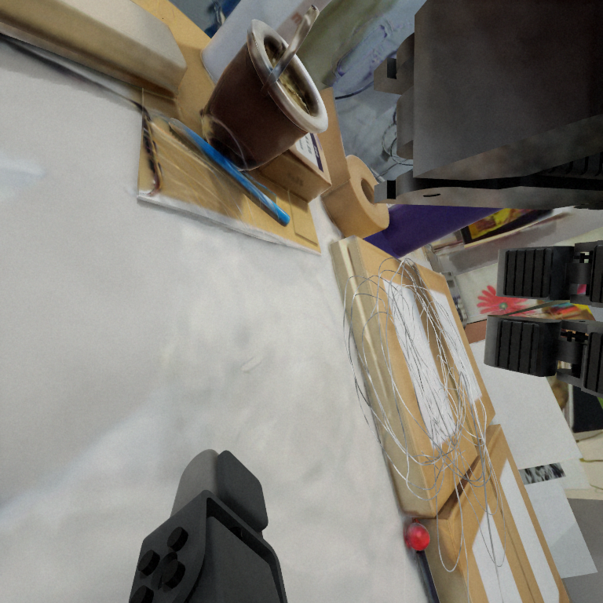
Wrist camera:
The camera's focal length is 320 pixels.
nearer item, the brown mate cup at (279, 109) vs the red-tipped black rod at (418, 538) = brown mate cup
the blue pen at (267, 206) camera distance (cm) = 33.8
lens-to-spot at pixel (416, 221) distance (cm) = 52.4
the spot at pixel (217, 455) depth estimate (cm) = 9.7
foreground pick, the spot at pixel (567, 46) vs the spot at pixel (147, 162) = spot at pixel (567, 46)
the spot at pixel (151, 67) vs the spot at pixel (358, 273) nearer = spot at pixel (151, 67)
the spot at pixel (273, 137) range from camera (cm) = 28.7
